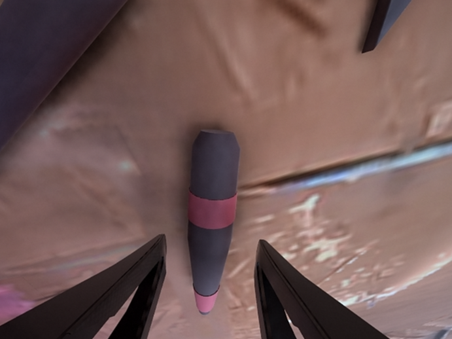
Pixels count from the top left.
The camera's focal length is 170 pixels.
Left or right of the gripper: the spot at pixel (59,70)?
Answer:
left
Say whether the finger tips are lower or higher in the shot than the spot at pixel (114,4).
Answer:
lower
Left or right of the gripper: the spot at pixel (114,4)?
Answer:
left
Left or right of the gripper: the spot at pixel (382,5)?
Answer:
right
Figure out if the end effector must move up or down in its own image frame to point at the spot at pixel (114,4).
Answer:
up
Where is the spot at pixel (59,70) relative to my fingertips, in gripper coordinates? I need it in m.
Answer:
left by 0.058 / up by 0.086 / forward by 0.006
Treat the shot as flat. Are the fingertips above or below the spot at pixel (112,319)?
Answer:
above
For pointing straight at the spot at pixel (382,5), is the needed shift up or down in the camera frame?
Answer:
up
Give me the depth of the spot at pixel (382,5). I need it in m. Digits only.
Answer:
0.069
